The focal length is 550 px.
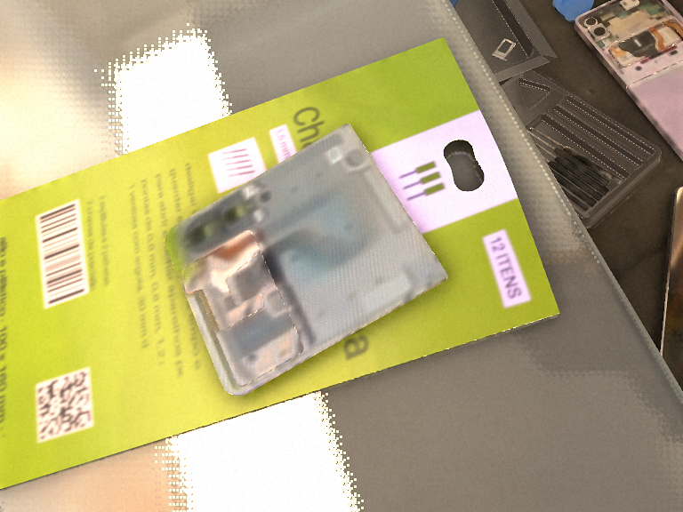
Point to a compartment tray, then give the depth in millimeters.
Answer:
(616, 151), 428 millimeters

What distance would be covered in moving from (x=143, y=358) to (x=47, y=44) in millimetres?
168

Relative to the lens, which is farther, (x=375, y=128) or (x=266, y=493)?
(x=375, y=128)

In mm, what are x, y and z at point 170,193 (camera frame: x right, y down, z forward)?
(-65, -24, 210)

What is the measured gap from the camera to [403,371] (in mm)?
169

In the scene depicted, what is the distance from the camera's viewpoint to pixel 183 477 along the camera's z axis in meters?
0.173

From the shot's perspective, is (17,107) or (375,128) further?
(17,107)

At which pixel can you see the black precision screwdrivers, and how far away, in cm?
(582,167), 42.6 cm

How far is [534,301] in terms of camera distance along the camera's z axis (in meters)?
0.165

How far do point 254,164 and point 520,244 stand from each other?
0.099 meters

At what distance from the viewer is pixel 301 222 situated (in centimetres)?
18.8

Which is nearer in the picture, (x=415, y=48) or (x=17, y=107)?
(x=415, y=48)

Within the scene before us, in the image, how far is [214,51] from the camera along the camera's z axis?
0.234 meters

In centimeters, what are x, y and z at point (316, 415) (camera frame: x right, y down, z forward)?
(-0.8, 4.9, 17.0)

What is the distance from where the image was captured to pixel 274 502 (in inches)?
6.46

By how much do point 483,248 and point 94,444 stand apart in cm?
14.1

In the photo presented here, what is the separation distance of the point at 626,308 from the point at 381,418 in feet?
0.256

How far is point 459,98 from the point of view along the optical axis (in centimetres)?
19.3

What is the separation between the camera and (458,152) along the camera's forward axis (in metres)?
0.191
